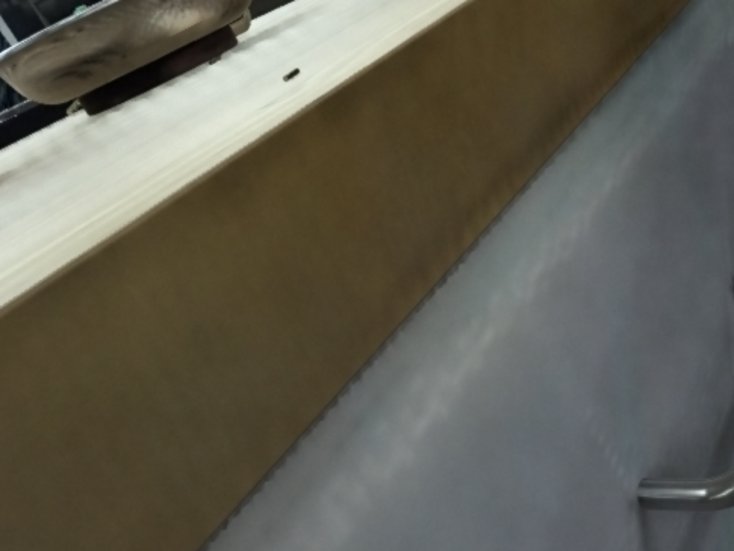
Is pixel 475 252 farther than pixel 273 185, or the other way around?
pixel 475 252

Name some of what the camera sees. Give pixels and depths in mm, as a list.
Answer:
- silver metal bowl [94,53]: 413 mm

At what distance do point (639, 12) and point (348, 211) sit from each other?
132mm

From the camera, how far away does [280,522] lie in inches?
4.51

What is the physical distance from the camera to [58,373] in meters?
0.094

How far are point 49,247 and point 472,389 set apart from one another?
7.3 cm

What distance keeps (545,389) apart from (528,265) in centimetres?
2.6

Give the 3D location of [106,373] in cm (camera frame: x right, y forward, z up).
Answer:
(-2.8, 9.8, -1.1)

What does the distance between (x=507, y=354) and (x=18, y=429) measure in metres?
0.093

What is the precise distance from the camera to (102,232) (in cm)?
10.6

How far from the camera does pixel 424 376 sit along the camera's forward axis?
14.1cm

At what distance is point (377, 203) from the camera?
5.29 inches

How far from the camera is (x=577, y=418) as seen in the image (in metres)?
0.177

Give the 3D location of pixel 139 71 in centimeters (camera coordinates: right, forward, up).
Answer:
(-10.6, 43.6, 9.6)

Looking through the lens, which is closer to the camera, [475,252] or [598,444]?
[475,252]

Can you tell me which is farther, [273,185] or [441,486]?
[441,486]

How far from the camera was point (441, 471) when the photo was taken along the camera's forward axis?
0.141m

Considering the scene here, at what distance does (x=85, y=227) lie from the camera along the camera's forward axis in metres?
0.116
